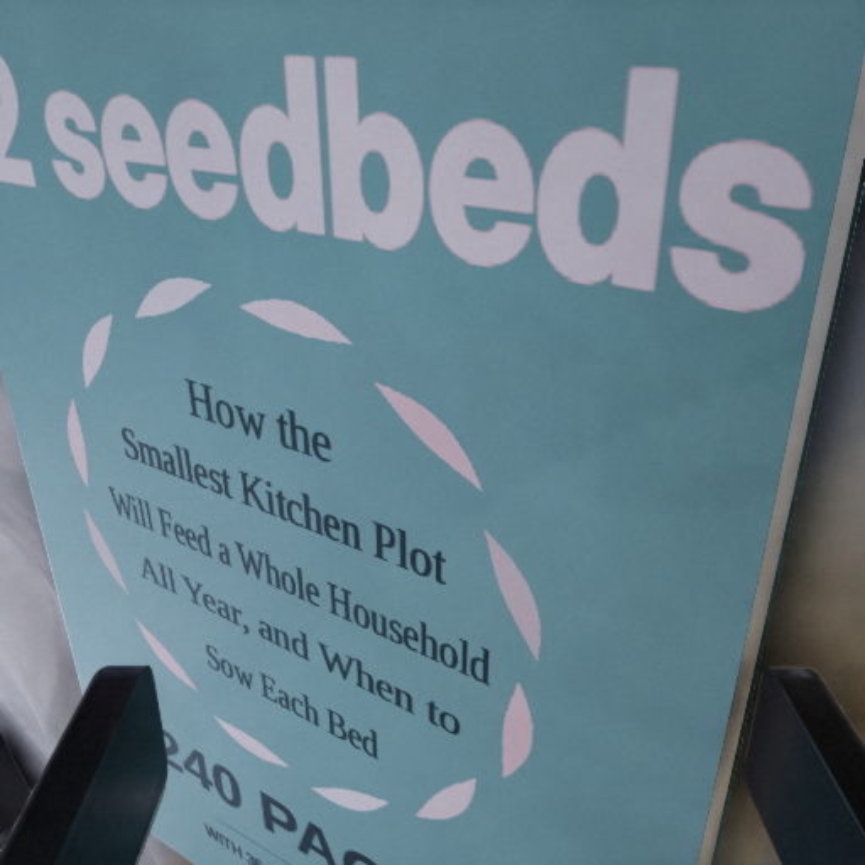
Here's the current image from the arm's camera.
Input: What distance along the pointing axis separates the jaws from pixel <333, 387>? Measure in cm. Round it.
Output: roughly 2 cm
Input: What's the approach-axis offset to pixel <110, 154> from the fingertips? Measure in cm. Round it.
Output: roughly 4 cm
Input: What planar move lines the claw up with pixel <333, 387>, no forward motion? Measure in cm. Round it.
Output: 2 cm to the left / 4 cm up
